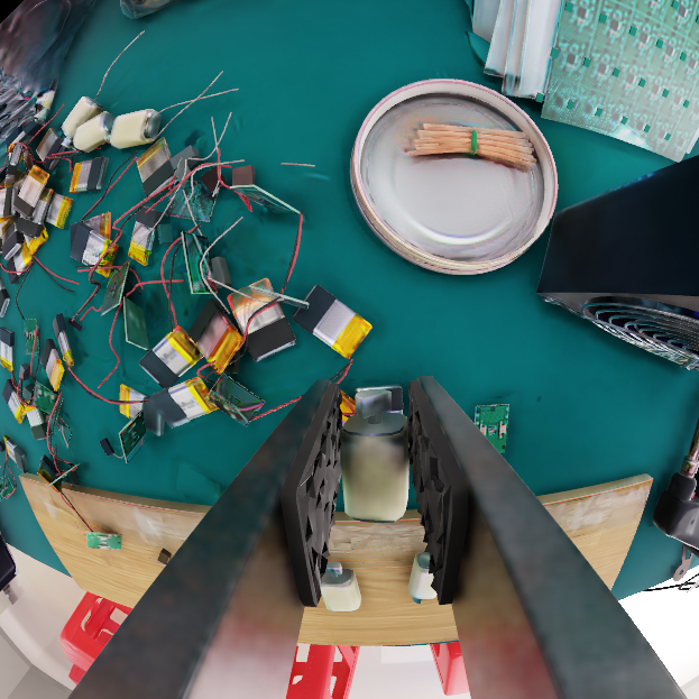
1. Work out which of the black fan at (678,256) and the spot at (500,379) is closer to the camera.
Should be the black fan at (678,256).
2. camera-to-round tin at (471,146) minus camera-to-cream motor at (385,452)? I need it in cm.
Just about 4.9cm.
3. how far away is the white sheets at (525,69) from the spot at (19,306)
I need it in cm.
I get 33.2cm.
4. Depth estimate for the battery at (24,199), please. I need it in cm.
Somewhere near 13.4cm.
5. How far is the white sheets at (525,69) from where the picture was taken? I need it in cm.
10.8cm from the camera.
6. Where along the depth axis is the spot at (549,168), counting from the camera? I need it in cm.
Roughly 12.0cm.
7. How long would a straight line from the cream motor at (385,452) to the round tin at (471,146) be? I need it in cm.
It's about 13.0cm.
